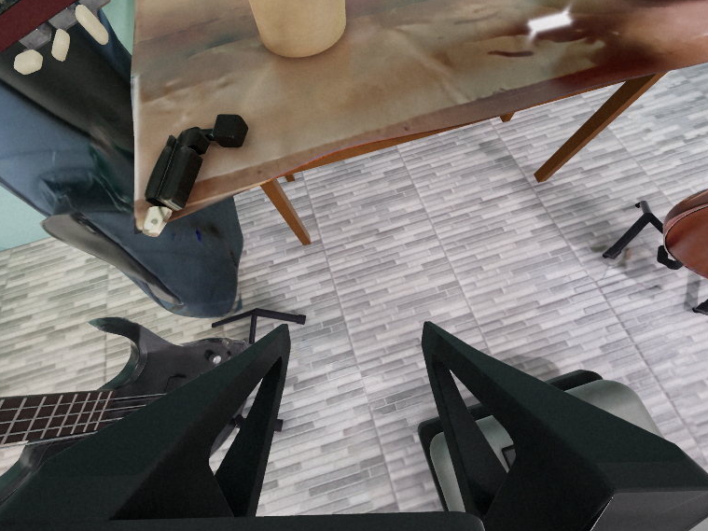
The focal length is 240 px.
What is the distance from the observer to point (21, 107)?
1.077ft

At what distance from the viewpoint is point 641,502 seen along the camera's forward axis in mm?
36

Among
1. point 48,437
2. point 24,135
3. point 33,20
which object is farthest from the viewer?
point 24,135

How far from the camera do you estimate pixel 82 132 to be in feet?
1.213

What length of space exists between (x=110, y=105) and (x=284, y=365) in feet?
1.758

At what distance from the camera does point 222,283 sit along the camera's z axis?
753mm

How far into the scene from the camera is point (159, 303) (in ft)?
1.987

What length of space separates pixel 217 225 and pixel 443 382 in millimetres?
772

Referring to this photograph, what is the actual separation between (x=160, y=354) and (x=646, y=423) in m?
0.981

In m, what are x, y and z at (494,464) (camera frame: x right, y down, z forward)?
(0.046, 0.066, 0.079)

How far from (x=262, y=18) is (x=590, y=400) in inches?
33.20

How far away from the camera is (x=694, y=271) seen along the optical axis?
24.71 inches

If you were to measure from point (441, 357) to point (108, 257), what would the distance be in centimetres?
65.6

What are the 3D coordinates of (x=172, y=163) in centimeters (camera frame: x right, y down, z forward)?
(-14.6, -8.2, 19.0)

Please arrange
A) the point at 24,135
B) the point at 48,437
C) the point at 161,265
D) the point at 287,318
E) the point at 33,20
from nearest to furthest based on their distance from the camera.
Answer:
the point at 33,20 → the point at 48,437 → the point at 24,135 → the point at 161,265 → the point at 287,318

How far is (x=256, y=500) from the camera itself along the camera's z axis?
0.255ft

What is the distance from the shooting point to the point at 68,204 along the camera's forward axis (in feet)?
1.377

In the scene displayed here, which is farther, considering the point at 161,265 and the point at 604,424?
the point at 161,265

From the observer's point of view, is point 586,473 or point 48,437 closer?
point 586,473

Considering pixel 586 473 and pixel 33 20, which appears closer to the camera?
pixel 586 473

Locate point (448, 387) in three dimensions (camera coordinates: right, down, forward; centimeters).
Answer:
(3.7, 4.9, 9.5)

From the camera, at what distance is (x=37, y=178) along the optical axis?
0.393 meters

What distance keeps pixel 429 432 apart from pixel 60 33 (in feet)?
2.684
